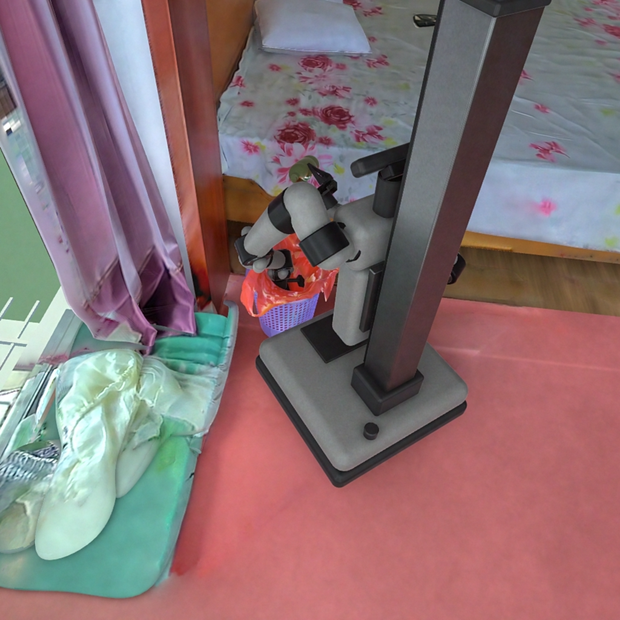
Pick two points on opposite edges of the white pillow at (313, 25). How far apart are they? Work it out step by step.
Actual span ≈ 44.2 cm
Opposite edges: (259, 24), (361, 27)
Span in the image = √((361 − 259)² + (27 − 24)²) = 102 px
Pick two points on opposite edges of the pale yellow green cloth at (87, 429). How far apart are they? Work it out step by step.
Actual span ≈ 58.8 cm
Opposite edges: (62, 557), (104, 350)
Span in the image = √((104 − 62)² + (557 − 350)²) = 211 px
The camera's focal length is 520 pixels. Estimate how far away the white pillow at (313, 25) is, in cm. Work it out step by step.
Depth = focal length × actual span / span in the image = 520 × 44.2 / 102 = 225.3 cm
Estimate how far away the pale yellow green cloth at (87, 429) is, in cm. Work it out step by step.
Depth = focal length × actual span / span in the image = 520 × 58.8 / 211 = 144.9 cm
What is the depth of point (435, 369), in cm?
154.7
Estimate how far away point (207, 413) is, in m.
1.57
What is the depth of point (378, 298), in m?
1.24
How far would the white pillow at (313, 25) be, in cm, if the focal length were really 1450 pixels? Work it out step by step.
Depth = focal length × actual span / span in the image = 1450 × 44.2 / 102 = 628.3 cm
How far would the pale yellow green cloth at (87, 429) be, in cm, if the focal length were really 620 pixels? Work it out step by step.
Depth = focal length × actual span / span in the image = 620 × 58.8 / 211 = 172.8 cm
